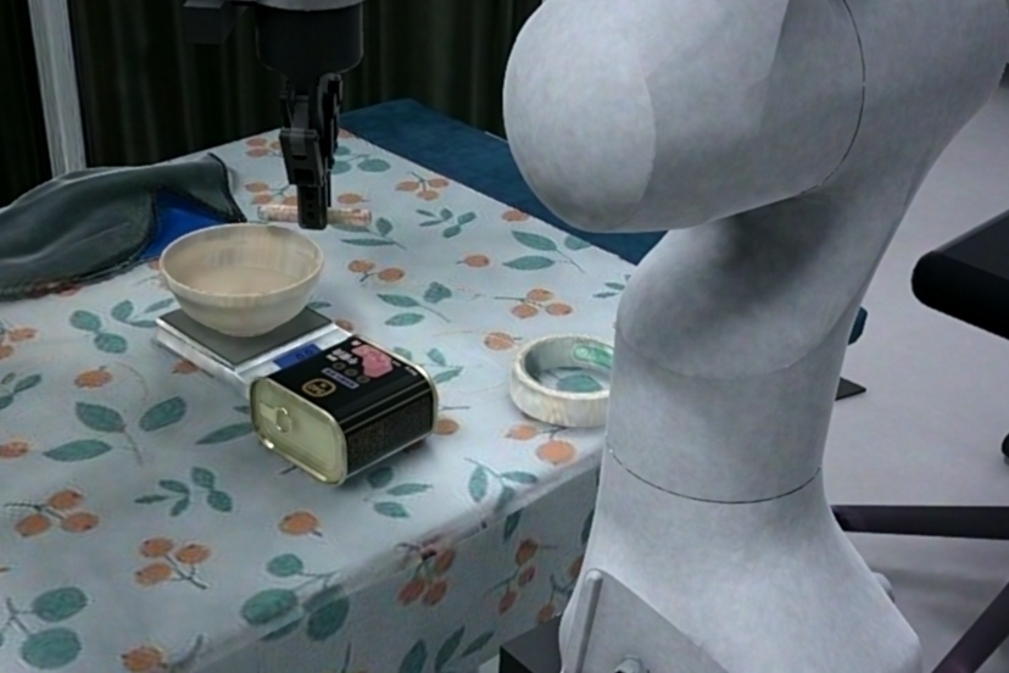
Before I do anything, I need to know how wide the black can is.
12 centimetres.
What's the camera's distance to the black can?
98 centimetres.
